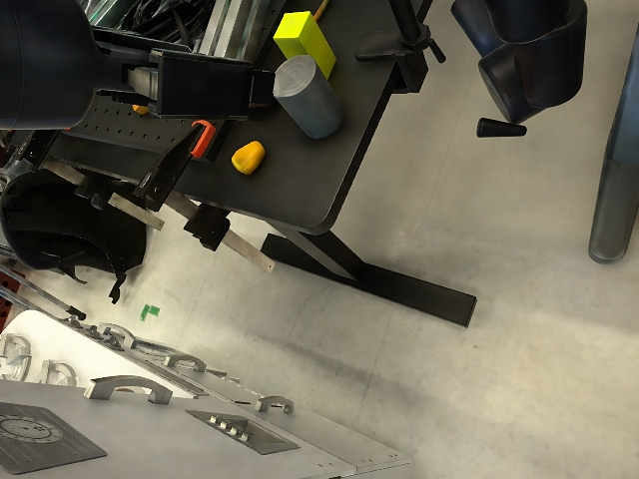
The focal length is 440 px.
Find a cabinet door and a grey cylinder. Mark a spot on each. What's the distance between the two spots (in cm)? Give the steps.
Cabinet door: pixel (203, 375), depth ≈ 95.3 cm
Grey cylinder: pixel (297, 89), depth ≈ 36.0 cm
Gap across the image ≈ 47.7 cm
Depth gap = 95.3 − 36.0 = 59.3 cm
Total distance = √(gap across the image² + depth gap²) = √(47.7² + 59.3²) = 76.1 cm
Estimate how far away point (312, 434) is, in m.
0.750
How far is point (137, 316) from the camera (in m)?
1.432
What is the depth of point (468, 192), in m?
1.097
